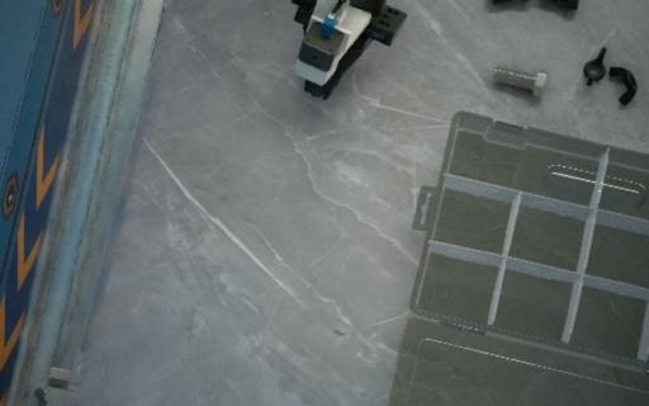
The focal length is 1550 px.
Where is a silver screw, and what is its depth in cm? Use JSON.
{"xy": [530, 79], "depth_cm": 151.2}
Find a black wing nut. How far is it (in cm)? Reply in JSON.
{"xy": [630, 95], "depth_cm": 151.4}
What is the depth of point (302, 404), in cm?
148.1
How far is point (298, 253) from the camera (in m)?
1.505
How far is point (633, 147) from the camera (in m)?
1.515
